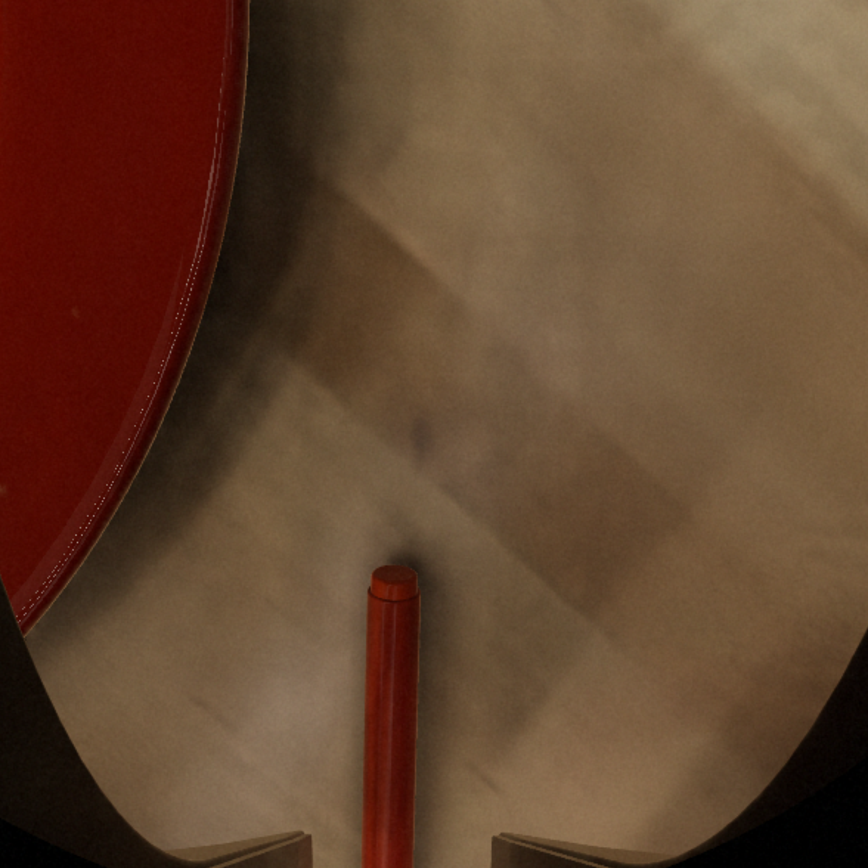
### Distance from the jaw tips to the red plastic stick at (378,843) along the approach axis in cm?
0.8 cm.

### What's the distance from the claw tips to point (231,228) in cm?
10.4 cm.

### How far is point (600,820) from the end effector fingertips in cm?
4.1 cm.

